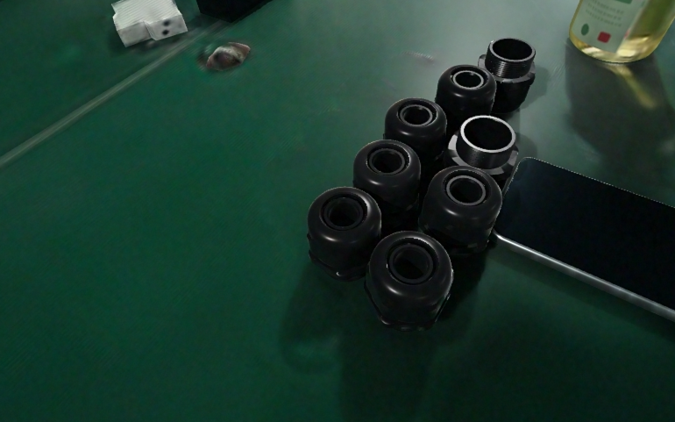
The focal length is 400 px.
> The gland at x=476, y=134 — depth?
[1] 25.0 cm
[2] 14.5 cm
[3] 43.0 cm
1
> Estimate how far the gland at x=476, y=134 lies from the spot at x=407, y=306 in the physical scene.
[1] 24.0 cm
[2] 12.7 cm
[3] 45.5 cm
2
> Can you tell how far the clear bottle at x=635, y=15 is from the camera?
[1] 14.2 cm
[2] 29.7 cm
2
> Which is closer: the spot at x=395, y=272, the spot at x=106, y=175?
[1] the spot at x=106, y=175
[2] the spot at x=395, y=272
2
